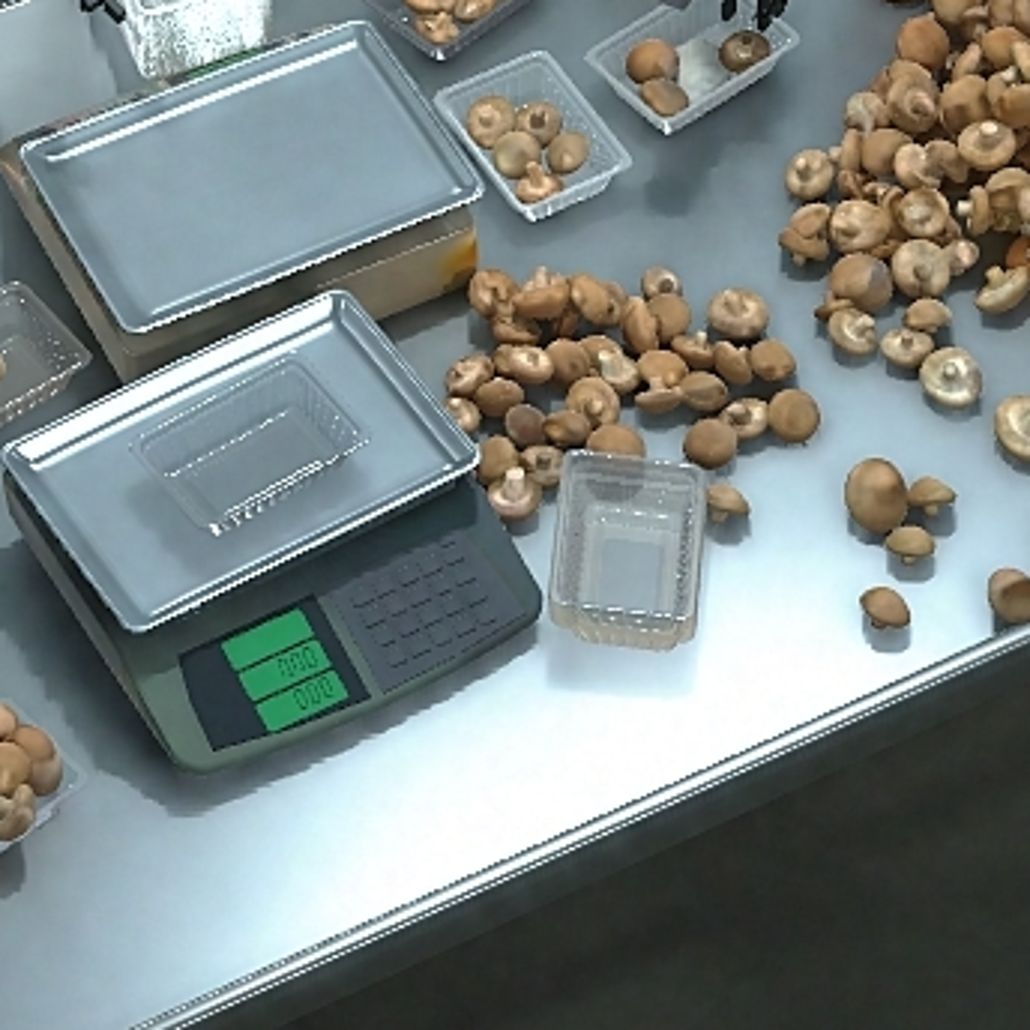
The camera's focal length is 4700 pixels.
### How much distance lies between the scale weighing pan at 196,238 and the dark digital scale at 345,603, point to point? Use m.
0.39

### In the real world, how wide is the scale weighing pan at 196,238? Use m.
0.34

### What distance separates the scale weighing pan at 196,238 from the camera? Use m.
4.00

